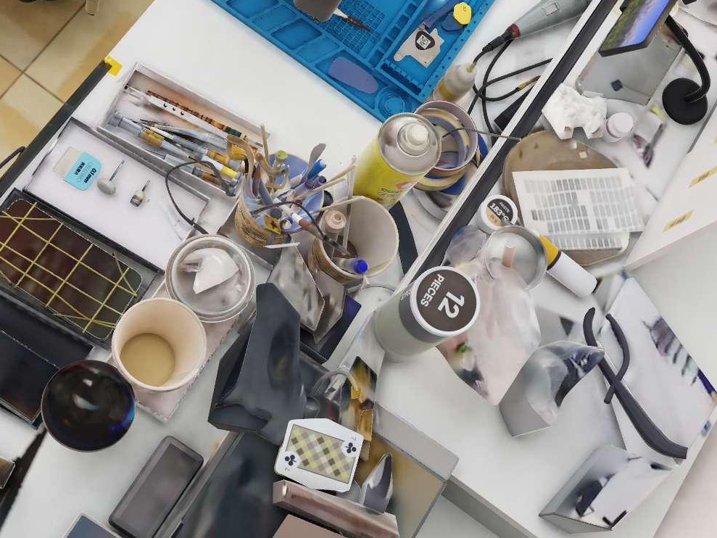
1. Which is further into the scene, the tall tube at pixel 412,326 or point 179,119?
That would be point 179,119.
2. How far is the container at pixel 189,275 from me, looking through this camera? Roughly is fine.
1.2 metres, roughly.
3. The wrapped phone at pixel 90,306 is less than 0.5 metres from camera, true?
No.
